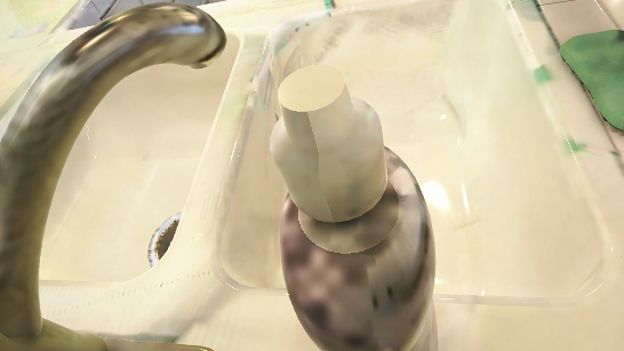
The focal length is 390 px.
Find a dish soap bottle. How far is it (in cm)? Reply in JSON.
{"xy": [360, 218], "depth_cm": 9.6}
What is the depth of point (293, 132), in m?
0.080
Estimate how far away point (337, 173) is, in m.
0.080
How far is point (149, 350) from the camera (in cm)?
29.7
